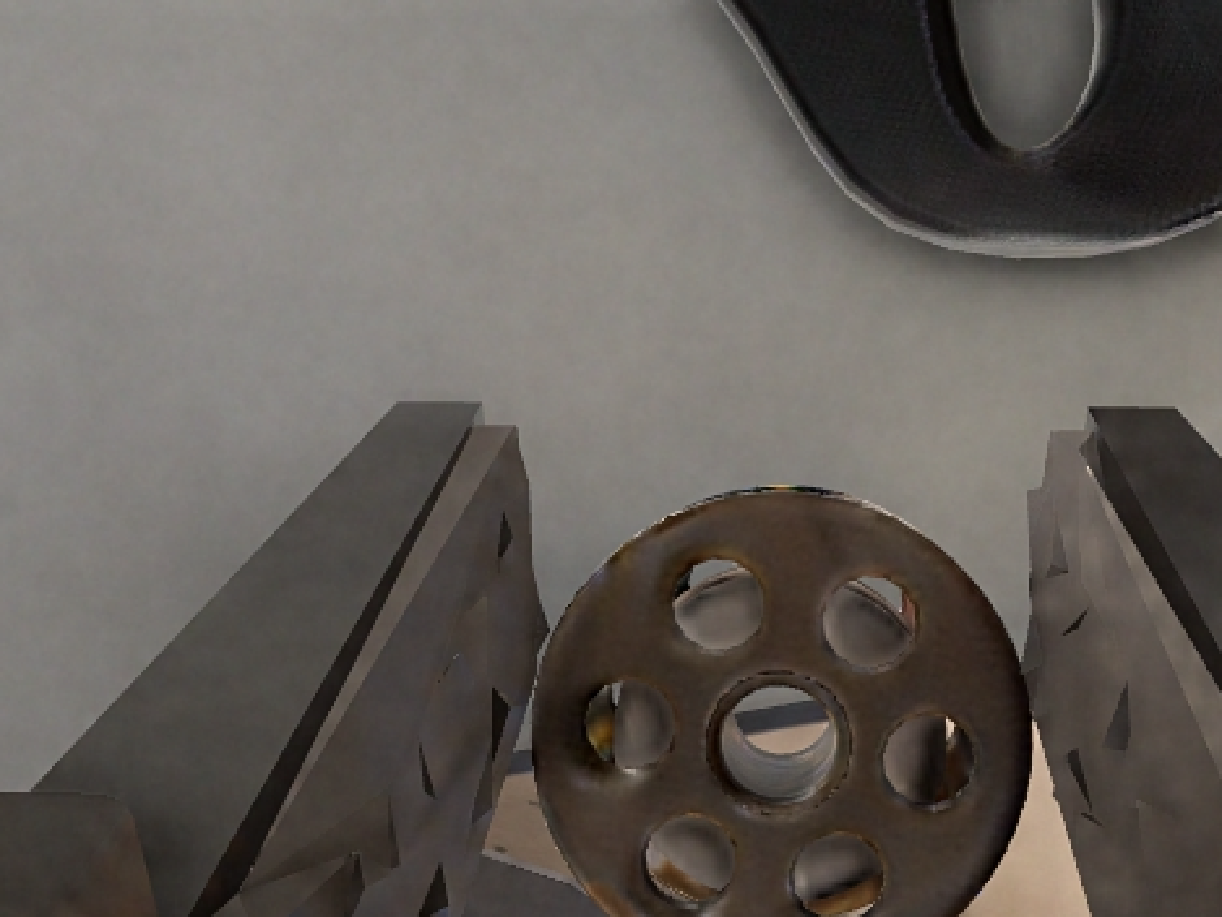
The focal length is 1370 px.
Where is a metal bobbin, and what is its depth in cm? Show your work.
Pixel: (845, 806)
Edge pixels: (604, 561), (958, 915)
Apparent size = √((958 − 604)² + (915 − 561)²) = 501 px
Actual size ≈ 2.6 cm
Distance from the camera = focal length × actual size / apparent size = 1370 × 2.6 / 501 = 7.1 cm
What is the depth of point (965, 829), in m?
0.071
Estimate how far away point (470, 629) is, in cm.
5.7
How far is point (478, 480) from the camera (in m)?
0.062
